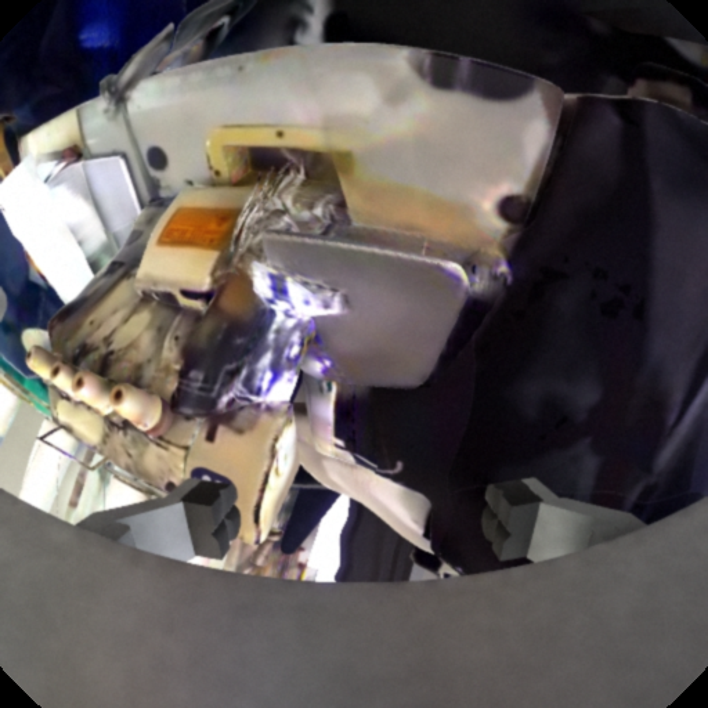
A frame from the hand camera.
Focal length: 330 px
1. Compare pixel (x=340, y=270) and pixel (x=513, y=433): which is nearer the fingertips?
pixel (x=340, y=270)
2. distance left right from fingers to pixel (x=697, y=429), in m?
right: 0.356
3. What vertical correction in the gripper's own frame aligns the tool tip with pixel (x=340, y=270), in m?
up: 0.088
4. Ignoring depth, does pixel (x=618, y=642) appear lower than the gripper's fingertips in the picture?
yes
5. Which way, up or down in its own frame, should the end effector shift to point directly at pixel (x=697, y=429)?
down
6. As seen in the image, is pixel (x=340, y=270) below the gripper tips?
no
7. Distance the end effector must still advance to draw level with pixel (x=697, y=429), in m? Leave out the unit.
0.116
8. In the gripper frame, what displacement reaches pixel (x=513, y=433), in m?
right: 0.133; down: 0.034; forward: 0.168
